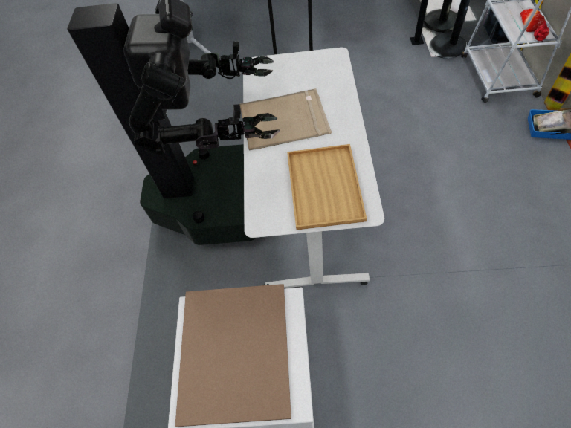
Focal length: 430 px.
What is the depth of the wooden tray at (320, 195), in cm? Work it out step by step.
Actual size: about 28.2 cm
Edges: (293, 190), (356, 182)
Apparent size = sqrt((356 - 293)^2 + (190 - 182)^2) = 64 px
Depth = focal length * actual size / apparent size = 430 * 28.2 / 64 = 189.5 cm
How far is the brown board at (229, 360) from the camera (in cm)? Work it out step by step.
Actual size: about 58.2 cm
Edges: (225, 288), (233, 422)
Apparent size = sqrt((233 - 225)^2 + (422 - 288)^2) = 134 px
Depth = focal length * actual size / apparent size = 430 * 58.2 / 134 = 186.8 cm
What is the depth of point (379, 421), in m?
2.117
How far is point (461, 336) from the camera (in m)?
2.311
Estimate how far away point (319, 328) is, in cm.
239.2
